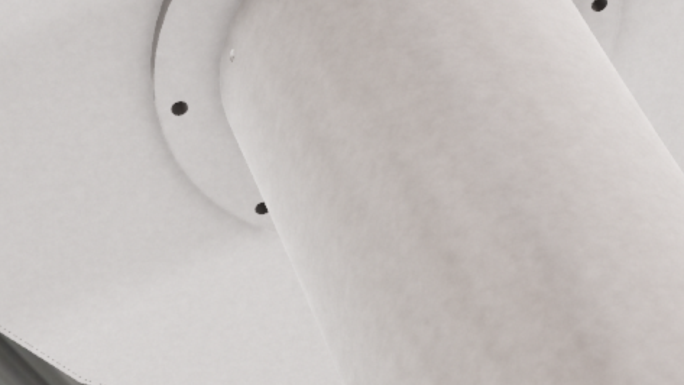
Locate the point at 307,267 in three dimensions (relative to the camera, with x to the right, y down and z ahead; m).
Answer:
(-0.015, 0.032, 0.645)

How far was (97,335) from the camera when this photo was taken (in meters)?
0.860

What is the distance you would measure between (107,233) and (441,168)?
0.282 meters

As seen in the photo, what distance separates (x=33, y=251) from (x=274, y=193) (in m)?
0.187

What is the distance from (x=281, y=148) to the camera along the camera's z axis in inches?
26.46

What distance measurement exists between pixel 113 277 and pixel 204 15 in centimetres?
18.0

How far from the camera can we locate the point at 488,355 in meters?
0.528

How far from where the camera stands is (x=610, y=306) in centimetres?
52.3

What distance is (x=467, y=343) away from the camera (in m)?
0.536

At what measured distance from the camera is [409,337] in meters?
0.559

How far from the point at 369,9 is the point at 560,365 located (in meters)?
0.216

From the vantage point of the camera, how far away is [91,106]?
0.758m

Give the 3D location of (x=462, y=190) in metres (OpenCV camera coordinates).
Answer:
(0.046, -0.001, 0.578)

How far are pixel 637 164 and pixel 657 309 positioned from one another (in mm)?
86

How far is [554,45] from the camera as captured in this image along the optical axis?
64.6cm

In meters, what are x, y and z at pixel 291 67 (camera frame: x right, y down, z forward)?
(-0.023, -0.057, 0.678)

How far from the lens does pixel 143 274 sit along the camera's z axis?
2.757 feet
